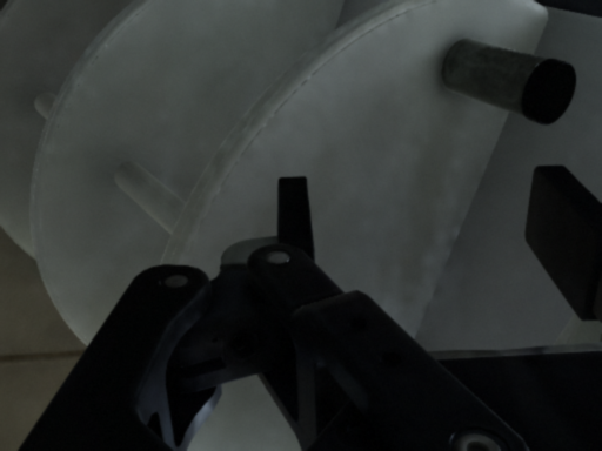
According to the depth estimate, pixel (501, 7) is 533mm from the camera.
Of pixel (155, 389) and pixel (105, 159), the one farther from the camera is pixel (105, 159).
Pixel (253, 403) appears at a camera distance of 552mm.
